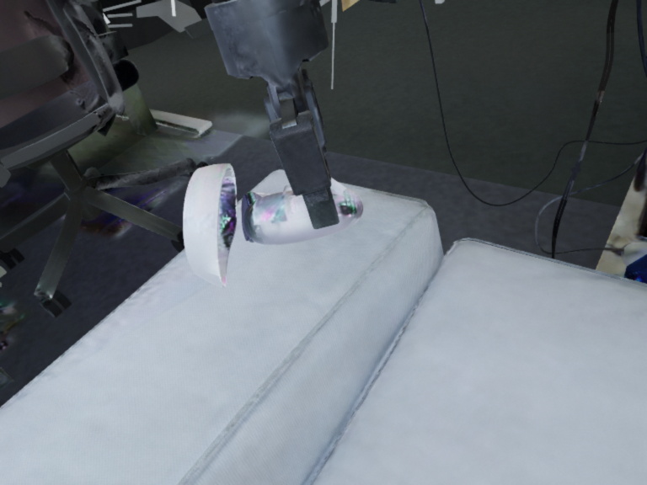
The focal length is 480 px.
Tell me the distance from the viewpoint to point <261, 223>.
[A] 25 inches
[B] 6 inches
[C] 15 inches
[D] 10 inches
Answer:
[C]
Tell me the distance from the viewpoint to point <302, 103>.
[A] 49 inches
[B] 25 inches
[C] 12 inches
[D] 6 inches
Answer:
[C]
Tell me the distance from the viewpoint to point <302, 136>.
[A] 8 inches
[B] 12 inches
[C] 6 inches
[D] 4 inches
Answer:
[B]
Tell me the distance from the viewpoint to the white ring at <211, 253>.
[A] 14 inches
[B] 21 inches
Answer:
[A]
